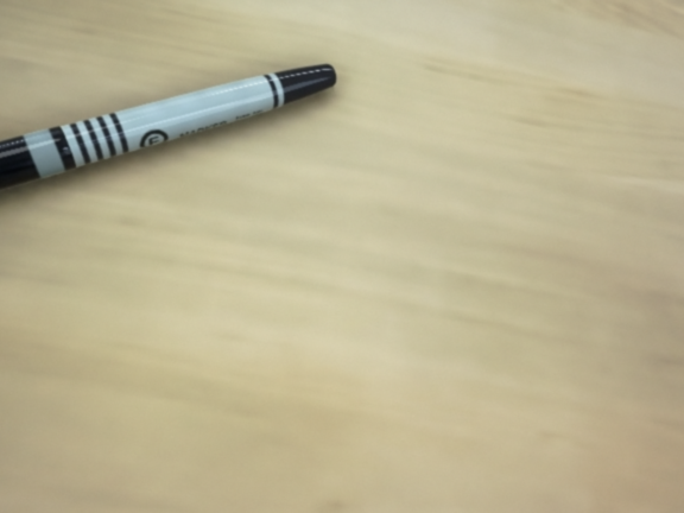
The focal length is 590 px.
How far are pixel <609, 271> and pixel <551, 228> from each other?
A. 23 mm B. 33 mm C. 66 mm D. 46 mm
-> A. 23 mm
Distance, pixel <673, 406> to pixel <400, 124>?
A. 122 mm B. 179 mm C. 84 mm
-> A. 122 mm
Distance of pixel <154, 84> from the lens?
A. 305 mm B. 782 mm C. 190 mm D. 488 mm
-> C. 190 mm
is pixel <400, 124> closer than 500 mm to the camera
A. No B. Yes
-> B. Yes
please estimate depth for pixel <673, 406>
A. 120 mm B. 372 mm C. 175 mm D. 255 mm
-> C. 175 mm
